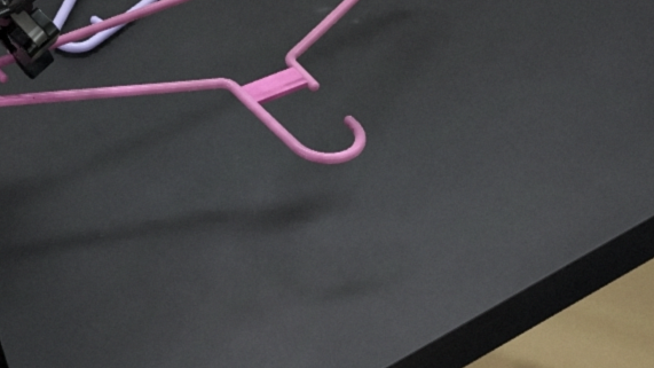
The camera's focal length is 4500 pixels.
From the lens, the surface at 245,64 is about 318 cm away.
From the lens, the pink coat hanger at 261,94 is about 303 cm away.
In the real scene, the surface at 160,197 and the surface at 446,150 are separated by 20 cm, point to point.
